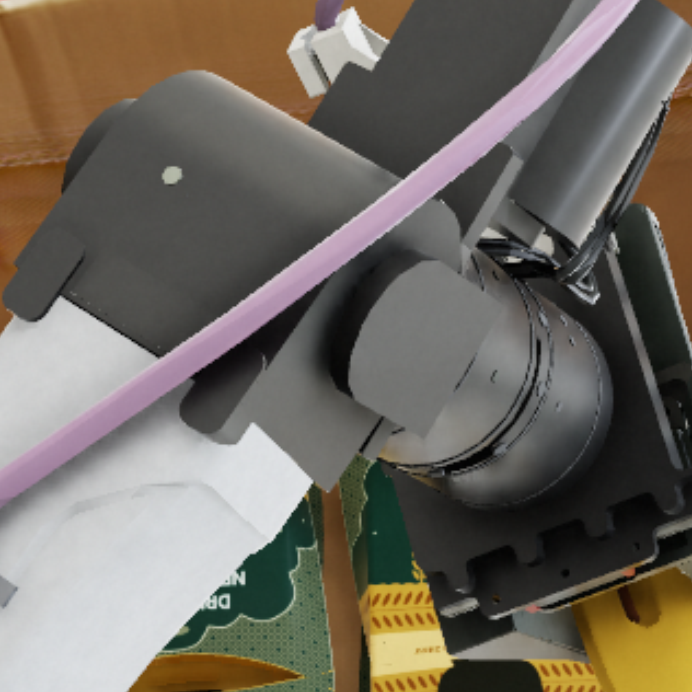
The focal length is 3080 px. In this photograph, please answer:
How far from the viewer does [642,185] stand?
1414 mm

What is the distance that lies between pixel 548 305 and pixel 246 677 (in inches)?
27.01

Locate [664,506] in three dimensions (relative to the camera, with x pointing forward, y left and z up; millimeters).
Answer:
(789, -81, -41)

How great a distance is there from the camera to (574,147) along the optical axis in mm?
718

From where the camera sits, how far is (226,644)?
1.426m

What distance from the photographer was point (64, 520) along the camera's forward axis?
63.8 centimetres

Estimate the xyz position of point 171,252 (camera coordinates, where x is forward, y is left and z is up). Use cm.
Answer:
(65.1, 3.7, 2.0)

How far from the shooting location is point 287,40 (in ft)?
4.317

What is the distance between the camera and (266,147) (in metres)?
0.658

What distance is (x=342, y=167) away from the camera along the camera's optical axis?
2.151 feet

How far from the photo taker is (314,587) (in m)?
1.450

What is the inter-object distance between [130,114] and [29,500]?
8.8cm

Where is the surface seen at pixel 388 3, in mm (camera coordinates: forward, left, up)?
(1299, -18, 145)

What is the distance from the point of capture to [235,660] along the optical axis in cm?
142.7
